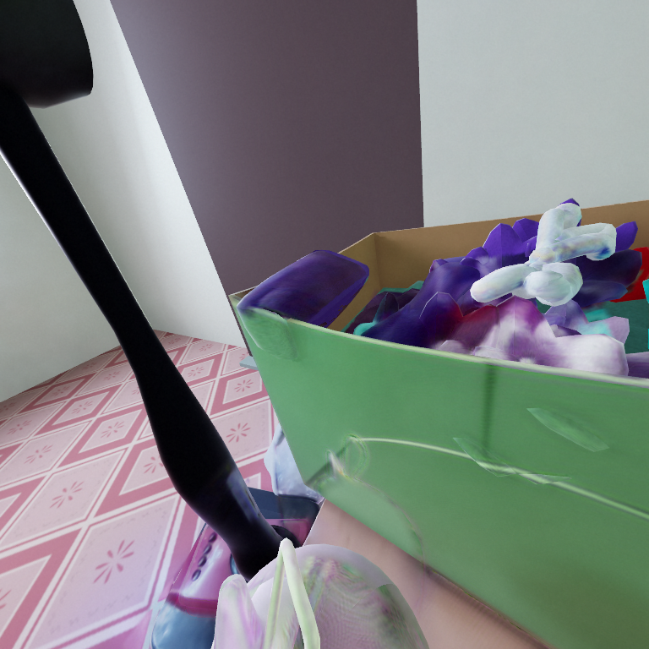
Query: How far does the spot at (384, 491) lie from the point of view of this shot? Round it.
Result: Roughly 11 centimeters.
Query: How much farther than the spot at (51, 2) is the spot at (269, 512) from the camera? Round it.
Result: Roughly 36 centimeters.
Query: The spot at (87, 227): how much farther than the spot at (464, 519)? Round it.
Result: Roughly 14 centimeters.
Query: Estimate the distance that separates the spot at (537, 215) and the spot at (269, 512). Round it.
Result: Roughly 65 centimeters.
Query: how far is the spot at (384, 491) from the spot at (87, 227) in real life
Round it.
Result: Roughly 31 centimeters.
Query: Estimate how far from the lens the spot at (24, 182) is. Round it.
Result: Roughly 20 centimeters.
